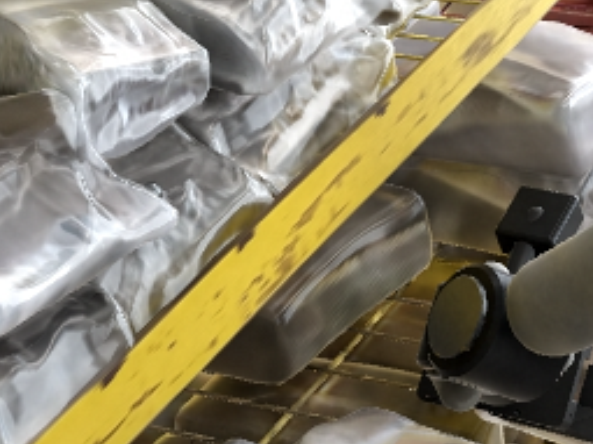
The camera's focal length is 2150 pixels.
I want to know how far pixel (108,96) is from the camera. Reply in plain English.

1.032 metres, roughly.

Under 0.6 metres from the camera, pixel (89,142)? Write 1 for yes and 0 for no.

0

distance from camera to pixel (117,47)? Reply in plain English.

That's 1.055 metres.

Please report the distance between the lens and pixel (124,94). Reply in plain English.

Estimated at 1.048 metres.

Tell me if pixel (361,1) is beyond 2 metres from the camera. Write 1 for yes and 0 for no.

0

How far from the camera would you say pixel (131,407) is? Reply in plain English.

It's about 1.042 metres away.

How far back from the lens is pixel (145,259)? Reply in plain English.

Around 1.059 metres.

How distant is pixel (117,47) from pixel (131,407)? Reply in plain English.

I'd say 0.175 metres.

